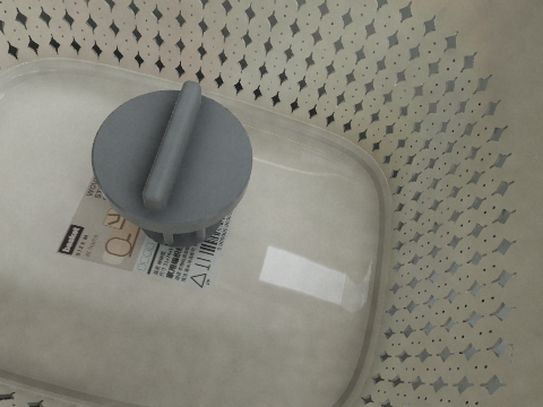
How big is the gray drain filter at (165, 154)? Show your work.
True span ~ 6.6 cm
Opposite edges: (114, 110), (230, 211)
Span in pixels = sqrt((230 - 114)**2 + (211 - 110)**2) = 154 px
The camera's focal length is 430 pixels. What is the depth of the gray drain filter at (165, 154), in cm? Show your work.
Distance = focal length * true span / span in pixels = 430 * 6.6 / 154 = 18.4 cm
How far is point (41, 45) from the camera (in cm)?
25.3
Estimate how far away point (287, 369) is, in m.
0.220
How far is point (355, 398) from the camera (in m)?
0.216
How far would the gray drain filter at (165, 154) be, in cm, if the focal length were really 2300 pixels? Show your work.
Distance = focal length * true span / span in pixels = 2300 * 6.6 / 154 = 98.6 cm
